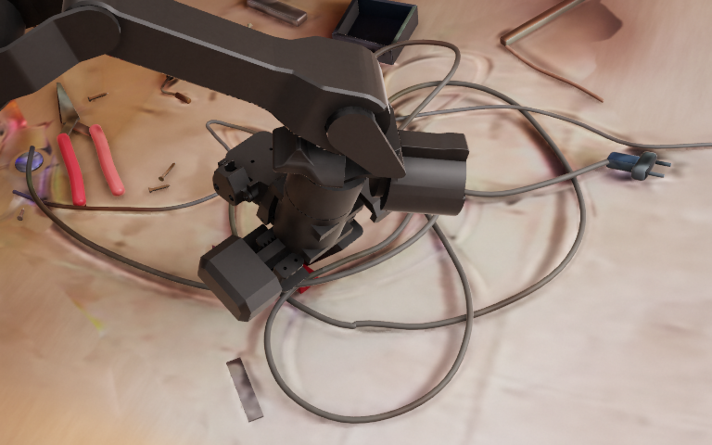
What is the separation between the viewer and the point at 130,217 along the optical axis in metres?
1.06

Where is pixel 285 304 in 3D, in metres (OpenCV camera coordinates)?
(-0.063, 0.072, 0.965)

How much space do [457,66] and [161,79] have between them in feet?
1.07

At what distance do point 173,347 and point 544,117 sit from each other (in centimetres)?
44.3

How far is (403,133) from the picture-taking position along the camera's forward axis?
817 mm

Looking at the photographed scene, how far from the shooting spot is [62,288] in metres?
1.00

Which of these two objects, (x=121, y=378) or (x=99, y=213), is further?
(x=99, y=213)

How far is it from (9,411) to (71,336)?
0.09 m

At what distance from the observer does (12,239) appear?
1050 millimetres

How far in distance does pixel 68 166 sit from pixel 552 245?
0.49 meters

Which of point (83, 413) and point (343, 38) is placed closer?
point (83, 413)

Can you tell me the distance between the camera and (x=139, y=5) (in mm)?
705

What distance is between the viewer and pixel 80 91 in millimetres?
1203

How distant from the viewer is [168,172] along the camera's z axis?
3.592ft

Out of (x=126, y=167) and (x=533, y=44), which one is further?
(x=533, y=44)

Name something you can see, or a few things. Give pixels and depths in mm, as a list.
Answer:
- grey metallic bar [286,11]: 1259 mm
- power cord [647,160]: 1031 mm
- grey flat metallic strip [252,414]: 883 mm

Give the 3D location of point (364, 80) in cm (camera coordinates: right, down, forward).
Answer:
(0.6, -9.8, 75.4)

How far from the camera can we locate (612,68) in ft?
3.80
